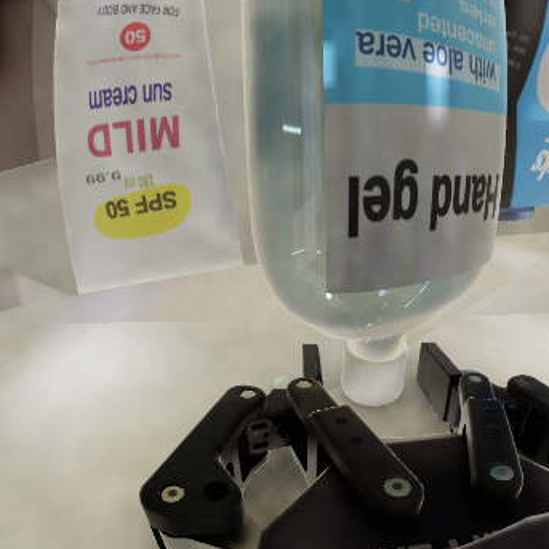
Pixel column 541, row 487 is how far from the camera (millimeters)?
Approx. 59 mm
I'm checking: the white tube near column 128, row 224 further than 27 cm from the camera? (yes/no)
No
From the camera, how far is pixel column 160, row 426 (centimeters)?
Approx. 14.6 cm
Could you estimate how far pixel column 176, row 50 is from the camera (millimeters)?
Approx. 114 mm
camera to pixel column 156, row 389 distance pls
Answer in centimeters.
Approx. 17.0 cm
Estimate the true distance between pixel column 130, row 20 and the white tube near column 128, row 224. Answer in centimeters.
Approx. 8.2 cm
